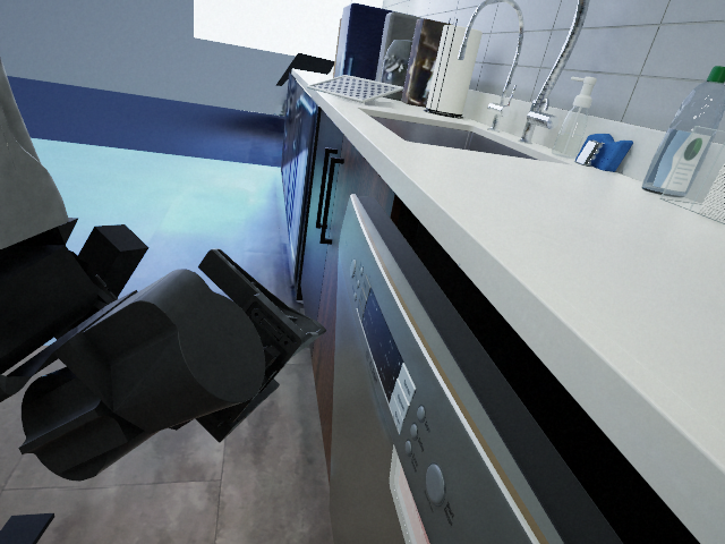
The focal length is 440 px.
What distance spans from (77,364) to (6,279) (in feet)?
0.164

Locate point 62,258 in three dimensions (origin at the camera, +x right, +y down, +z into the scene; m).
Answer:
(-0.155, -0.007, 0.226)

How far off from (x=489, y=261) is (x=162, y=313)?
0.271m

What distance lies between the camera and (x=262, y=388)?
31.5 centimetres

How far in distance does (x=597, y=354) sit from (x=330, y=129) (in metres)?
1.198

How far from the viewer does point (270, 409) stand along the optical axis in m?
1.323

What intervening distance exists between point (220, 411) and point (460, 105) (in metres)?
1.530

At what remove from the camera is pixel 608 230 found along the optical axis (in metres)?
0.507

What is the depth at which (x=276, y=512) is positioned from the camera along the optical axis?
40.69 inches

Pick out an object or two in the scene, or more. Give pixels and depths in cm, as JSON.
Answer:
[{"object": "dirty sign", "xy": [408, 504], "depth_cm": 31.9}, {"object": "clear soap pump bottle", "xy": [569, 149], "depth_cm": 105.9}, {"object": "blue sponge", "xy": [611, 163], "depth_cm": 96.3}]

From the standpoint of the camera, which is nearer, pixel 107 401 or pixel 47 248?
pixel 107 401

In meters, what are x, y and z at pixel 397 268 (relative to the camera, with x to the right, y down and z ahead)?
(0.034, -0.004, 0.431)

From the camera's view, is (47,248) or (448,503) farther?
(448,503)

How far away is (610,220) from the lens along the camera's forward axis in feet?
1.818

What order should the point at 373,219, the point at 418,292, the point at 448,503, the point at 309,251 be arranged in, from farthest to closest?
the point at 309,251, the point at 373,219, the point at 418,292, the point at 448,503

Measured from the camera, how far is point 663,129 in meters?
0.900

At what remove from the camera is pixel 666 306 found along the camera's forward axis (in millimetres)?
331

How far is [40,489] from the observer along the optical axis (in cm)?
99.1
